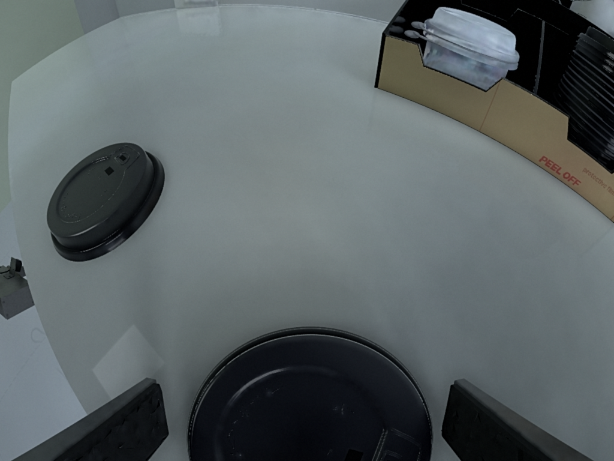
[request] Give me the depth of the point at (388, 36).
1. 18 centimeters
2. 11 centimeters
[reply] 1. 18 centimeters
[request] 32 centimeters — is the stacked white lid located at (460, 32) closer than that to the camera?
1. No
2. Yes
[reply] 2. Yes
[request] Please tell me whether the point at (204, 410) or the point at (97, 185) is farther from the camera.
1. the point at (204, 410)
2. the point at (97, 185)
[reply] 2. the point at (97, 185)
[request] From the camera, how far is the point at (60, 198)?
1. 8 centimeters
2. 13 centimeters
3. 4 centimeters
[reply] 2. 13 centimeters
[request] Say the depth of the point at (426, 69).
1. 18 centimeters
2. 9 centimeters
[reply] 1. 18 centimeters
